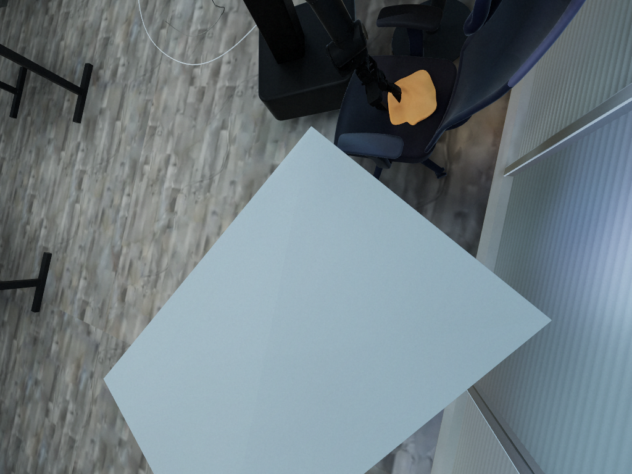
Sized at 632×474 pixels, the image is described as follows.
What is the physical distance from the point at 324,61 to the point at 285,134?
54.1cm

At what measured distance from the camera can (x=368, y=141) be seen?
84.8 centimetres

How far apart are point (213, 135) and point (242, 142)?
0.308 meters

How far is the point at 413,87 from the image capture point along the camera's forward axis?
3.170 ft

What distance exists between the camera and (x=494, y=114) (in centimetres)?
127.6

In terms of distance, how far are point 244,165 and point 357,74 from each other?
1204 mm

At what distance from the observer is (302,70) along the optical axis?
1.301 metres

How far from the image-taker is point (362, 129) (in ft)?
3.413

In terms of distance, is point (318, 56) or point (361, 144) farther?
point (318, 56)

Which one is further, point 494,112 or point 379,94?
point 494,112

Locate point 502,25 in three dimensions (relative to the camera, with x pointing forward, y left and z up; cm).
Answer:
(67.0, -57.4, 65.0)

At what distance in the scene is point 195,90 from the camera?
194.3cm

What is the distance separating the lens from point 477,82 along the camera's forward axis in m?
0.717

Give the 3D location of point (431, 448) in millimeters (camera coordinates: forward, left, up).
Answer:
(1257, -667, -1219)

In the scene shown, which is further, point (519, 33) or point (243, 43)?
point (243, 43)

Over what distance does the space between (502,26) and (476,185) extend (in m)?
0.790

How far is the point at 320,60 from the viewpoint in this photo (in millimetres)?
1271

